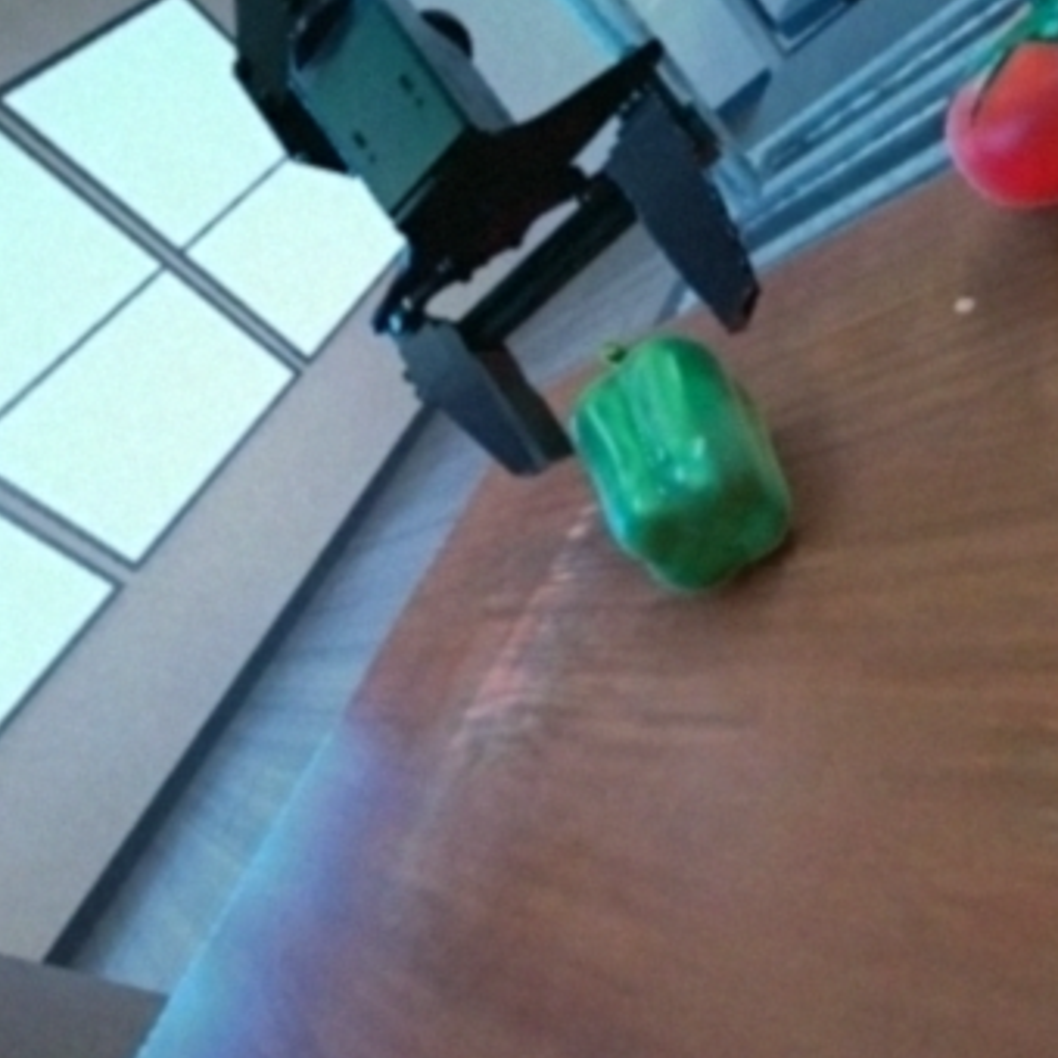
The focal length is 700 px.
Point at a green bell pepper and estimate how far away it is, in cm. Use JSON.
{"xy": [701, 471], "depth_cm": 14.3}
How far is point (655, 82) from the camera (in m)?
0.157
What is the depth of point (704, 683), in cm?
15.3
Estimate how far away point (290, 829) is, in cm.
25.7
